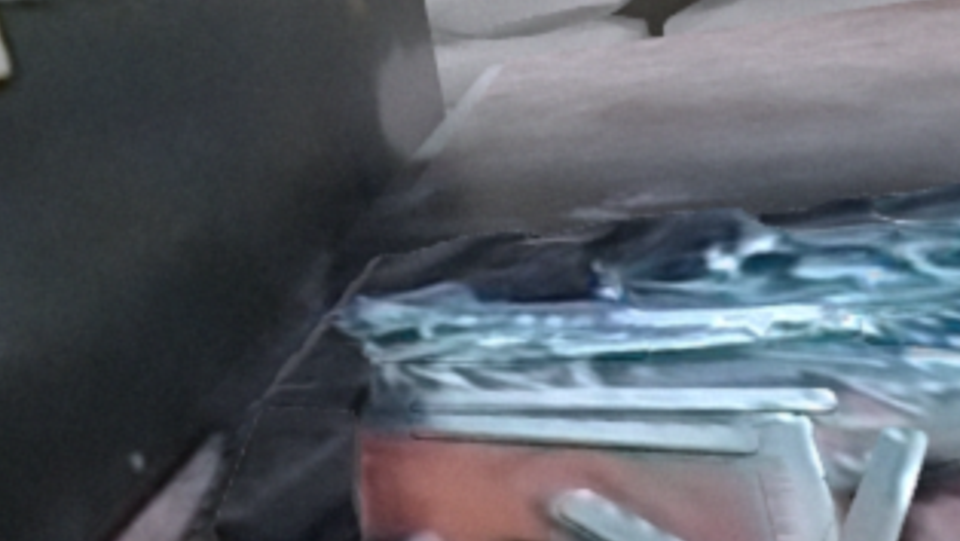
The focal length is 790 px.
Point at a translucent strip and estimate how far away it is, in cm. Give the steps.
Location: (551, 432)
Edges: (412, 425), (757, 442)
Size in pixels = √((757 - 412)² + (442 - 425)²) = 345 px
Real size ≈ 9.8 cm
Depth = focal length · real size / size in pixels = 790 · 9.8 / 345 = 22.4 cm
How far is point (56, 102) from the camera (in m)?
0.23
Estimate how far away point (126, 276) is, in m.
0.26
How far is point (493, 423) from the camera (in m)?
0.23
